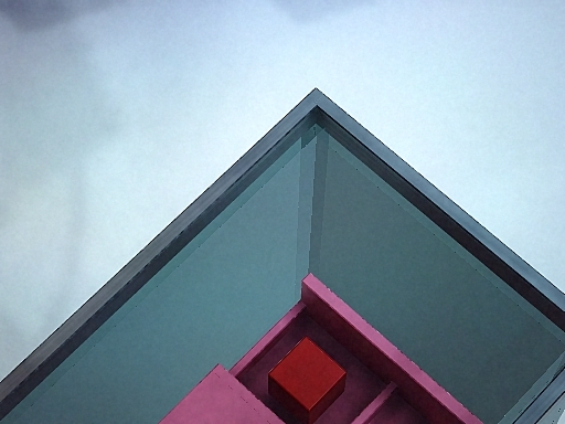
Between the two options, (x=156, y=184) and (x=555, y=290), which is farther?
(x=156, y=184)

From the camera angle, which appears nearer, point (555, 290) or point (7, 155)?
point (555, 290)

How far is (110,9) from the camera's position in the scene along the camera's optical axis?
51.8cm

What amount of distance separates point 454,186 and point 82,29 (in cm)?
12.7

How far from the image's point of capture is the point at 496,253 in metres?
0.342

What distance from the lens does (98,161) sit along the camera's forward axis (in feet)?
1.628

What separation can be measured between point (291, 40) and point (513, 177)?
8.2 centimetres

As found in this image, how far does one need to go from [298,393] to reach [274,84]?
125 mm

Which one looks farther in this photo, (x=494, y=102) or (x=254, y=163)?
(x=494, y=102)

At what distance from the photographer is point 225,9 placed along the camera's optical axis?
0.519m

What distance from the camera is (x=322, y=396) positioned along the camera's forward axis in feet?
1.367

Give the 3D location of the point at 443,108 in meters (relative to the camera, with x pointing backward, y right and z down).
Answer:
(-0.505, 0.050, -0.032)

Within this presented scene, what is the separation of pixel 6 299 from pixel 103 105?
69 mm

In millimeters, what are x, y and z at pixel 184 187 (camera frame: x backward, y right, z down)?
(-493, -29, -7)

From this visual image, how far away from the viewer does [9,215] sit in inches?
19.23

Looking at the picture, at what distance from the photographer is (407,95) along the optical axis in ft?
1.662

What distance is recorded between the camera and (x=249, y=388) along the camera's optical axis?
43.3cm
